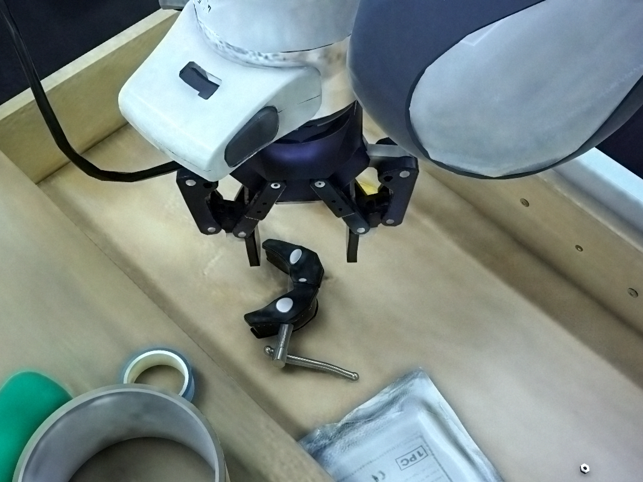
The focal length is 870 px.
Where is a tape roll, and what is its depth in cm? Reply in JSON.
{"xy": [40, 458], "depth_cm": 36.8}
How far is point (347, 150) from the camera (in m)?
0.469
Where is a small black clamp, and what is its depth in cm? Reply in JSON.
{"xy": [297, 266], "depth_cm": 62.5}
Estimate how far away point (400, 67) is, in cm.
27.9
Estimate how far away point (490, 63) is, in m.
0.266
